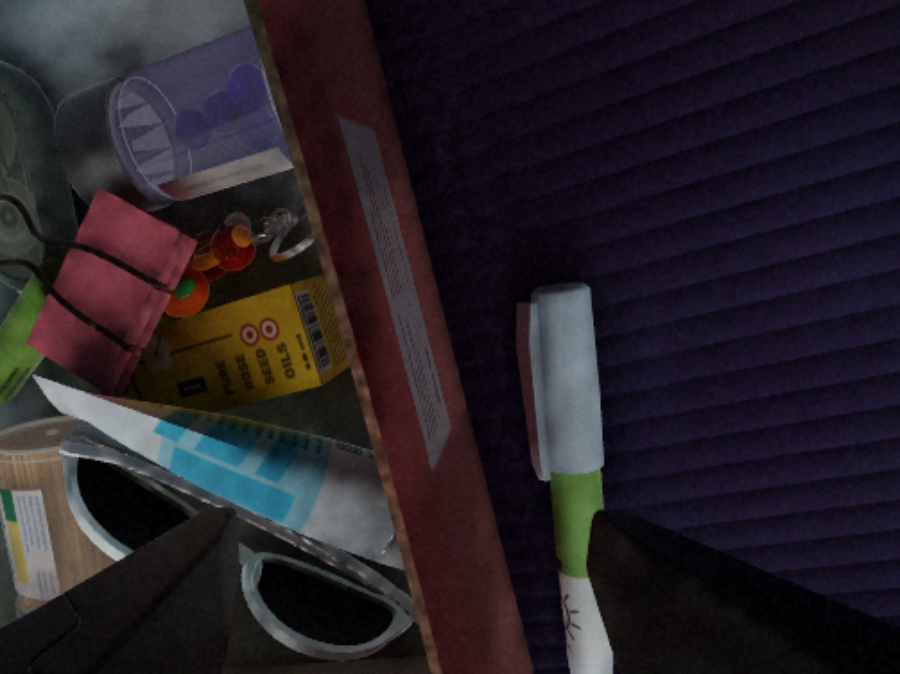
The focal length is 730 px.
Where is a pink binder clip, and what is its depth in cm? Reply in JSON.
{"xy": [94, 339], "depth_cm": 20.7}
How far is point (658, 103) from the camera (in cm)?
19.3
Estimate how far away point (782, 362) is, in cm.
20.1
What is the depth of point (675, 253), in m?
0.202
